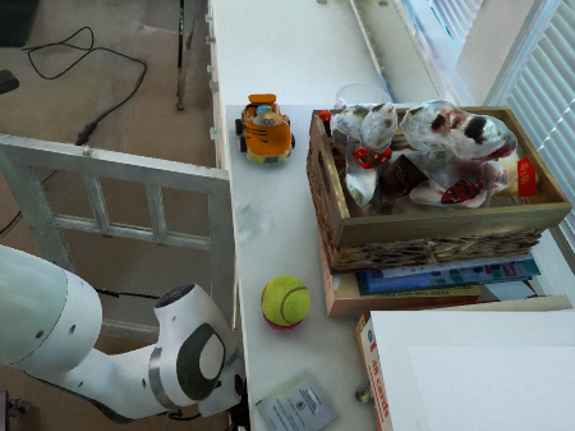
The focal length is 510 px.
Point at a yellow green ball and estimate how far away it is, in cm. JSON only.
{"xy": [279, 305], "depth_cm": 62.2}
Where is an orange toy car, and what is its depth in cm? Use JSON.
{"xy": [270, 124], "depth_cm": 84.9}
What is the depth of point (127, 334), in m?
1.58
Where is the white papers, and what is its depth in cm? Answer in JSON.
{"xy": [477, 330], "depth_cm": 58.3}
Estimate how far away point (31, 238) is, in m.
1.91
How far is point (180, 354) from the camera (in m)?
0.69
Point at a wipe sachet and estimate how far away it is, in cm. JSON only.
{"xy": [300, 403], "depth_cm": 61.7}
